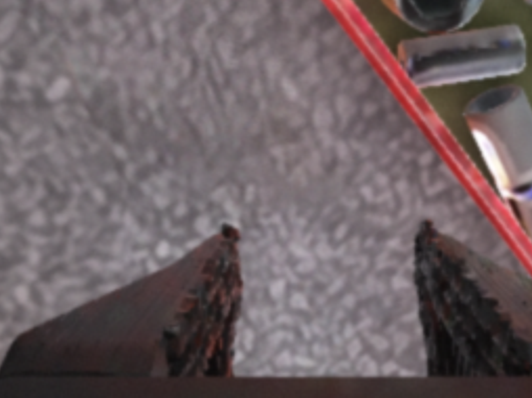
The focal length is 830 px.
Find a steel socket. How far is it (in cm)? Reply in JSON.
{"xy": [470, 53], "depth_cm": 24.3}
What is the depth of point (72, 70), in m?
0.251
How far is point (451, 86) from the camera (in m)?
0.260
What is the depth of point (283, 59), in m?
0.256
